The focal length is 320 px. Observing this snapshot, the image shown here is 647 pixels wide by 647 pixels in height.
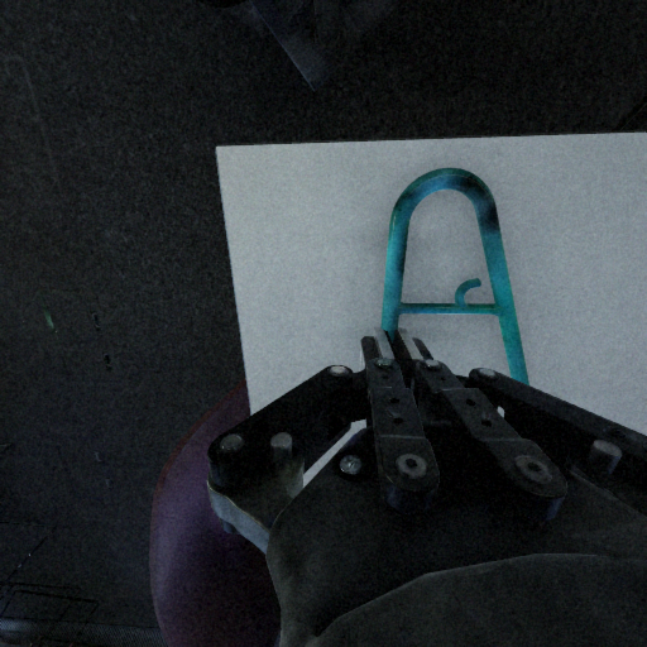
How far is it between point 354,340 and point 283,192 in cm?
9.6

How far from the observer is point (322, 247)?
0.595ft

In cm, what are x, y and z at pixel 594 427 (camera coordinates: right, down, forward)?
(7.7, 2.9, 9.0)

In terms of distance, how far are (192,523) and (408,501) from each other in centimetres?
37.1

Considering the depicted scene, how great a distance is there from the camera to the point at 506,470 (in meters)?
0.067

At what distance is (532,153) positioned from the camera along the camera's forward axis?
0.519ft

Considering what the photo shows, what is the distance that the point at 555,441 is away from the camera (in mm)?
96

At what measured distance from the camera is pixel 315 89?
28.10 inches

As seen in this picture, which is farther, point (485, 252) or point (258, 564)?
point (258, 564)

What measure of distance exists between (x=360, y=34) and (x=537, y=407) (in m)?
0.838

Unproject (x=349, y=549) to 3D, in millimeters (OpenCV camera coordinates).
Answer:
(5, 43, 60)

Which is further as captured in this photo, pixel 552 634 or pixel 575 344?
pixel 575 344

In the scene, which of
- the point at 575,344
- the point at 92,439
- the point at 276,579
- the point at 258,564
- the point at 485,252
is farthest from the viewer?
the point at 92,439

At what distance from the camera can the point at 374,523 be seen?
0.065 m

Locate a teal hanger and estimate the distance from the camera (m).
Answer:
[456, 180], 0.130 m

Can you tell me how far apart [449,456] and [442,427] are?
0.011 metres

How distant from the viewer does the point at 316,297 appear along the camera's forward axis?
0.634 feet

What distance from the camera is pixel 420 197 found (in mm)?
134
